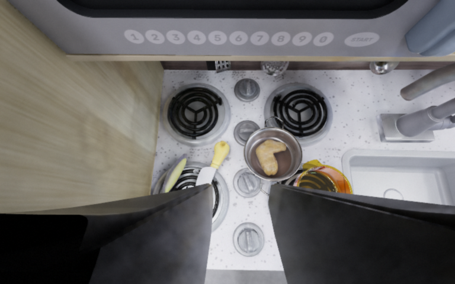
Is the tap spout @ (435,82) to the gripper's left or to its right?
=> right
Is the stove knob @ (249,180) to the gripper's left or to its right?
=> right
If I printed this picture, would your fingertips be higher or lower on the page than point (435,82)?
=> lower
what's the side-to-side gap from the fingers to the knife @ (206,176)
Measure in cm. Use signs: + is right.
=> -4.3
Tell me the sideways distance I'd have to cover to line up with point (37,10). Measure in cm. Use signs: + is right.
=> -13.4
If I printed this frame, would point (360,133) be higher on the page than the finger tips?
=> yes
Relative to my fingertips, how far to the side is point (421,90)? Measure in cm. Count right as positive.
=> 24.8
